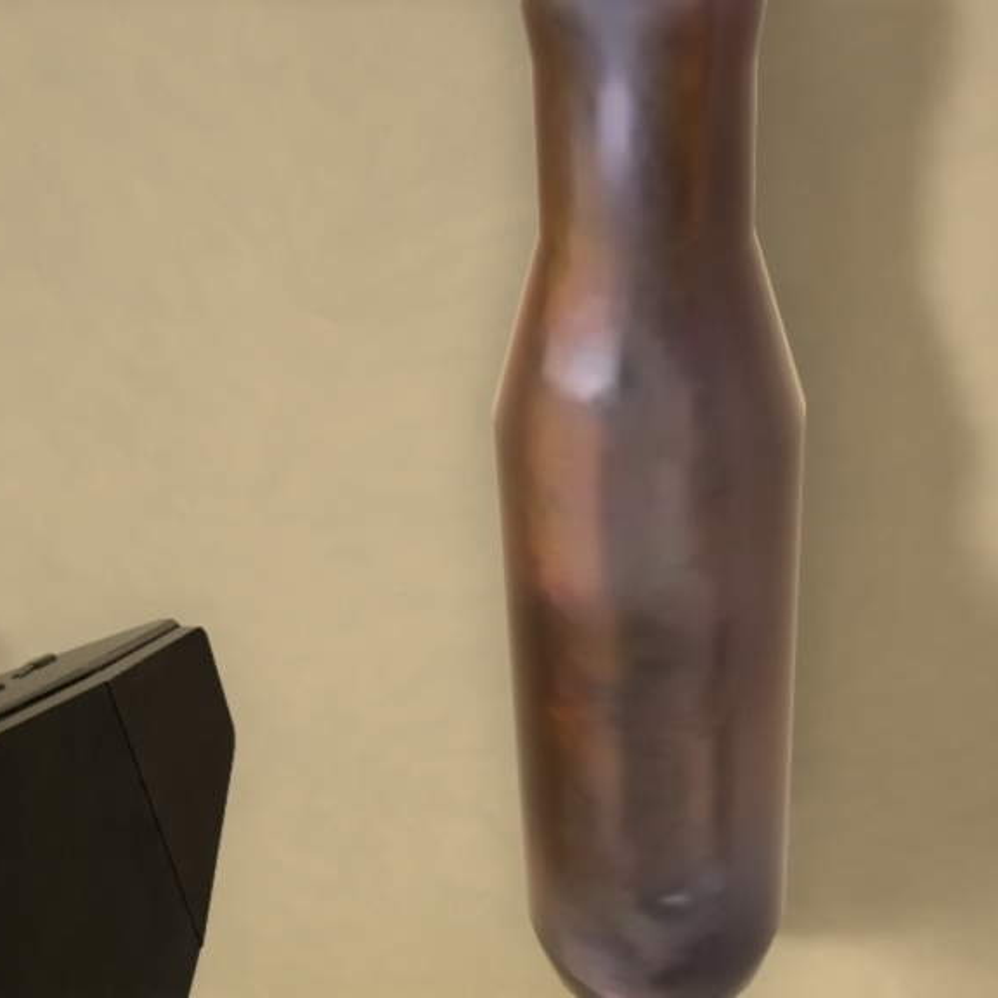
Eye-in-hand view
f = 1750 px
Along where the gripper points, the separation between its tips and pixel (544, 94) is 0.02 metres.
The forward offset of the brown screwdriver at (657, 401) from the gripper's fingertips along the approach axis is 0.01 metres.
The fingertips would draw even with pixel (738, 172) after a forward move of 0.02 metres.
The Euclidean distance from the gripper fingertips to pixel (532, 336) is 0.02 metres.
